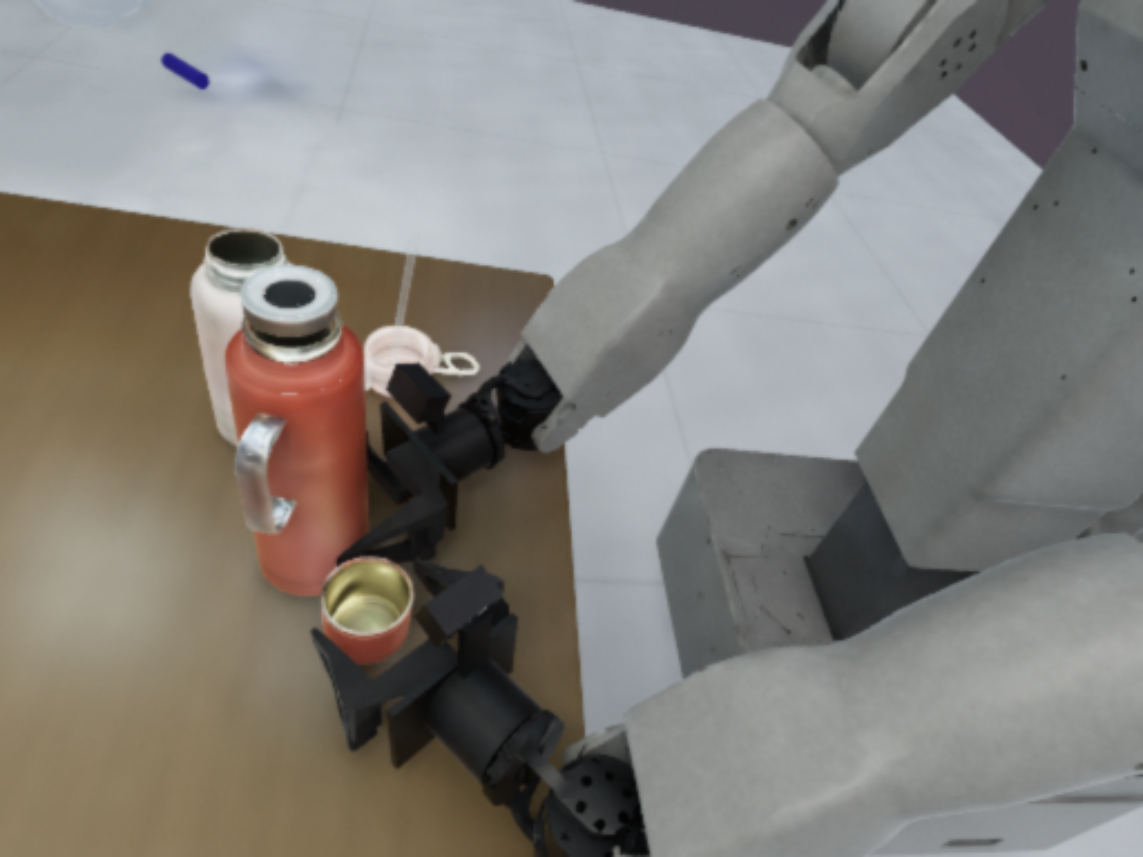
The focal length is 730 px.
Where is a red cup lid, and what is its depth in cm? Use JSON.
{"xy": [356, 614], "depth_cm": 55.3}
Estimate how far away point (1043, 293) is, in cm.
60.8
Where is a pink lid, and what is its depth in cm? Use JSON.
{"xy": [402, 349], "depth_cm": 74.6}
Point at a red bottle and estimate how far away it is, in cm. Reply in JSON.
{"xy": [289, 492], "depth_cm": 46.9}
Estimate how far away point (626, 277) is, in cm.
59.4
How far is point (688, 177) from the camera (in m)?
0.58
